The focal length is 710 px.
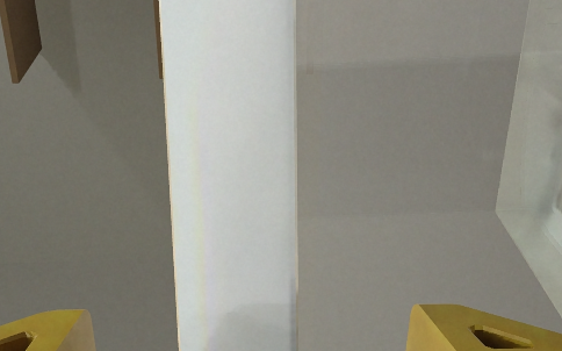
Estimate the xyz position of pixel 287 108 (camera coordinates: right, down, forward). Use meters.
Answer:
(0.001, -0.009, 0.096)

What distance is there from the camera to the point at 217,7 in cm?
9.0

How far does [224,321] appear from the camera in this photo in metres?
0.10

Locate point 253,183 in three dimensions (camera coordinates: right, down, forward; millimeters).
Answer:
(-4, 1, 98)

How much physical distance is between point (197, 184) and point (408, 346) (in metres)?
0.04

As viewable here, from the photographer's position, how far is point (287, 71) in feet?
0.31

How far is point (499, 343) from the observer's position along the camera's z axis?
0.08 meters

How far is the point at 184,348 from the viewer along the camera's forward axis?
0.10 m

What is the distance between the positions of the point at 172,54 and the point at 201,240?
0.087ft

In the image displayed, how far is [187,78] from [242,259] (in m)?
0.03

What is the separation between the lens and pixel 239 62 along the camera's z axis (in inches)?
3.65

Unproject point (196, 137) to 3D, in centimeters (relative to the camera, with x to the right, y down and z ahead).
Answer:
(-1.1, -0.5, 9.5)

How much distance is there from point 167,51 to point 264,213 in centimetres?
2.6

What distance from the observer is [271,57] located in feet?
0.31

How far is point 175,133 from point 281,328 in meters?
0.03

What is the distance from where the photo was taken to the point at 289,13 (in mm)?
92

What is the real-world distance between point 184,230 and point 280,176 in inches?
0.61

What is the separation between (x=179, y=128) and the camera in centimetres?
9.5

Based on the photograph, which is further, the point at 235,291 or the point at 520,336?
the point at 235,291

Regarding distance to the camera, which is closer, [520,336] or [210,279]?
[520,336]
